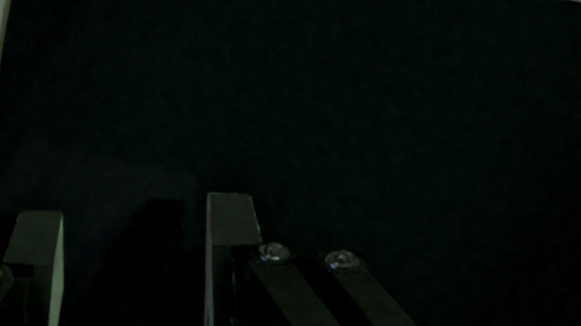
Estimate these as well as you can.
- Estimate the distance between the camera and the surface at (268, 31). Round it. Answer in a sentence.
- From where the picture was taken, the surface at (268, 31) is about 23 cm away.
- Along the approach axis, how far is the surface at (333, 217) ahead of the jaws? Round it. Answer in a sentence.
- Counting only the direction the gripper points, the surface at (333, 217) is ahead of the jaw tips by 3 cm.
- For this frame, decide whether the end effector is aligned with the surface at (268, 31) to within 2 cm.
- no
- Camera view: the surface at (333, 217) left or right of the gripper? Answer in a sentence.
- The lateral correction needed for the surface at (333, 217) is to the right.
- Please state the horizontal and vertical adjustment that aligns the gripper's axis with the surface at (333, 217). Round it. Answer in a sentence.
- The sideways and vertical offset from the gripper's axis to the surface at (333, 217) is 4 cm right and 1 cm down.
